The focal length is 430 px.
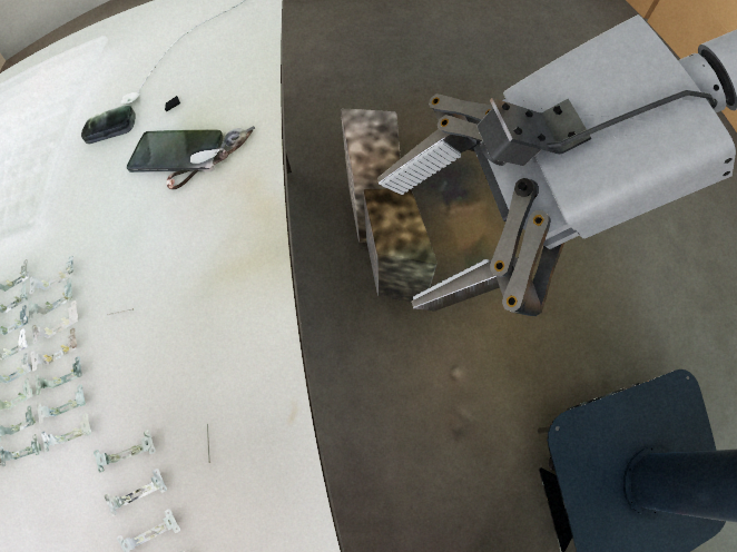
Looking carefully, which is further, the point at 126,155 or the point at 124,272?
the point at 126,155

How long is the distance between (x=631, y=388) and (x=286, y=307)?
920 mm

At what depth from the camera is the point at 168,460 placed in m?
0.481

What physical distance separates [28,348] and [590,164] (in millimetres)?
778

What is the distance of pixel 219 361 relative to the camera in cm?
52.9

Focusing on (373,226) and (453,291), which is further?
(373,226)

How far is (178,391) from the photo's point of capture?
20.28 inches

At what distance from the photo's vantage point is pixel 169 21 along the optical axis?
839 mm

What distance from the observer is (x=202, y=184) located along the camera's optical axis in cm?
63.7

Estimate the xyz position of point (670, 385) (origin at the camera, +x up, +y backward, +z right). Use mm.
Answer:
(-284, -938, 830)

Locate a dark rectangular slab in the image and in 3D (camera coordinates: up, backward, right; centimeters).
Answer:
(159, 149), at (22.2, -65.7, -35.9)

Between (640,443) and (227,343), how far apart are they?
3.323ft

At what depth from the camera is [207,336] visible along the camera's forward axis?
0.542m

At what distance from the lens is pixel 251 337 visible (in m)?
0.539

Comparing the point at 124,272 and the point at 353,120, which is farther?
the point at 353,120

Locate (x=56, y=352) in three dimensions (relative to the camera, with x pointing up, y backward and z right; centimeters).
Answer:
(-9.7, -54.2, -49.5)

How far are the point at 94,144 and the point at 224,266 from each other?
435mm

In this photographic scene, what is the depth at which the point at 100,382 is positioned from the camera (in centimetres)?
52.2
